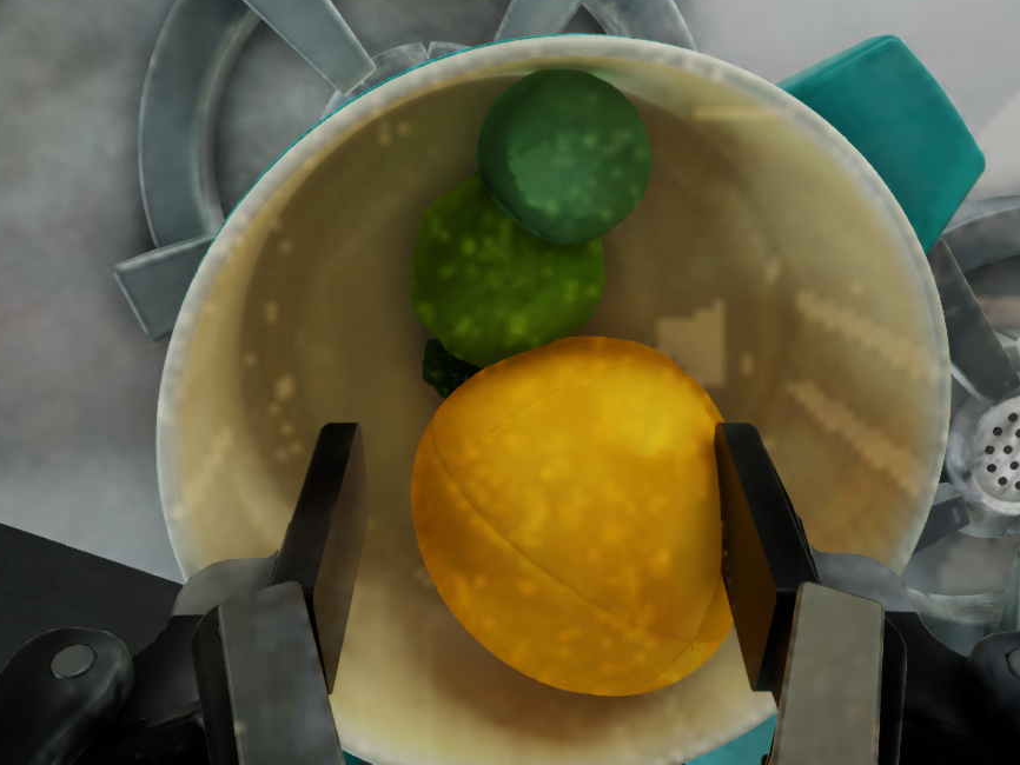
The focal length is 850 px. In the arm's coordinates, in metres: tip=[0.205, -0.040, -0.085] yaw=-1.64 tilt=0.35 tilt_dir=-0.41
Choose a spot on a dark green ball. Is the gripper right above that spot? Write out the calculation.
Dark green ball: pixel (551, 147)
Going straight down, the gripper lands at: (530, 427)
Gap right in the picture ≈ 0.000 m
Gap up in the picture ≈ 0.052 m
Picture right, in the arm's axes = (cos(yaw), sin(yaw)) = (cos(-1.64), sin(-1.64)) = (-0.069, -0.998)
Picture up, in the arm's axes = (-sin(yaw), cos(yaw)) = (0.998, -0.069)
Move = gap right × picture right + gap up × picture up = 0.000 × (-0.069, -0.998) + 0.052 × (0.998, -0.069) = (0.052, -0.004) m
Goal = tip + move = (0.205, -0.040) + (0.052, -0.004) = (0.257, -0.044) m
Length of the move = √(0.052² + (-0.004)²) = 0.052 m
Lined up (within 0.02 m)? 0.052 ≥ 0.02, so no
